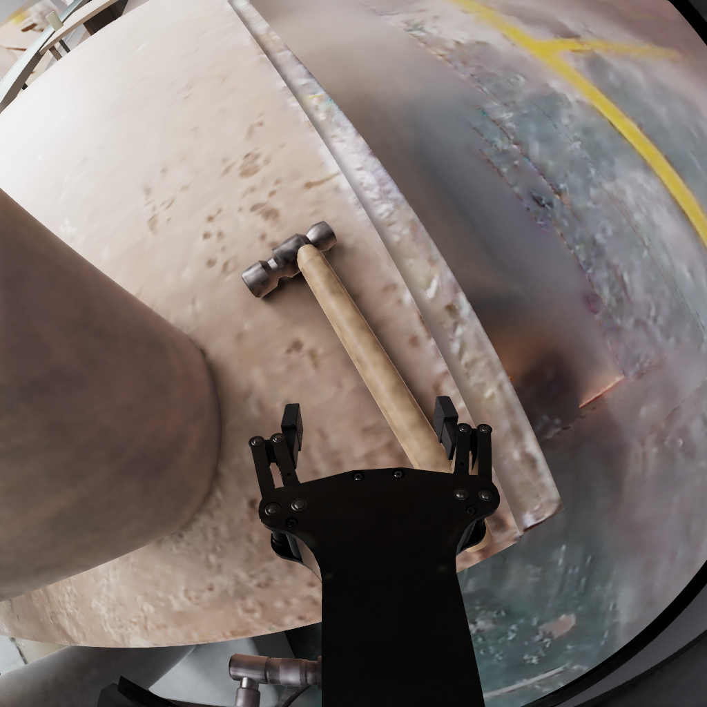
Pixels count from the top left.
Could you estimate how far the spot at pixel (259, 256) is from the camera, in inches? Roughly is fine. Say it as you would aloud. Answer: Thirteen inches.
What's the camera's distance to the spot at pixel (83, 510), in inches? Roughly is fine. Say it as you would aloud. Answer: Five inches.
depth from camera for the hammer at (421, 447)
In inches, please. Roughly is fine. Say it as you would aloud. Answer: Ten inches.
